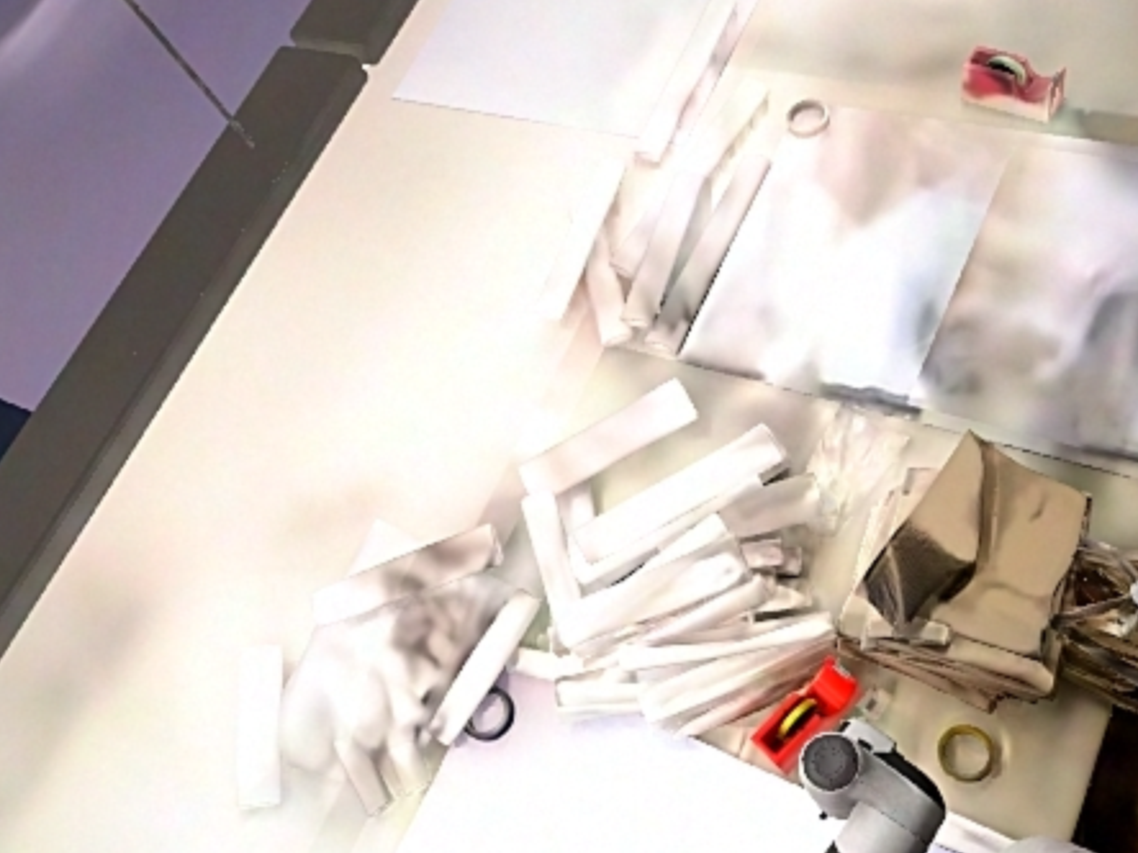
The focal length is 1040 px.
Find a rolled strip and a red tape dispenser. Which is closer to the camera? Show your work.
Rolled strip: pixel (348, 594), depth ≈ 205.6 cm
Red tape dispenser: pixel (818, 702), depth ≈ 182.7 cm
Depths: 182.7 < 205.6
Closer to the camera: red tape dispenser
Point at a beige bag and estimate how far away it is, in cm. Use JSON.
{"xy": [987, 656], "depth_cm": 162.6}
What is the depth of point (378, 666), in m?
2.014
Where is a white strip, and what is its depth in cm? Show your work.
Position in the image: (738, 633)
Opposite edges: (619, 659), (834, 623)
Apparent span = sqrt((834 - 619)^2 + (659 - 623)^2) = 218 px
Real span ≈ 37.5 cm
Distance from the camera = focal length * real span / apparent span = 1040 * 37.5 / 218 = 178.9 cm
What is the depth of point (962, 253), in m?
2.136
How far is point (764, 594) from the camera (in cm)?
183.5
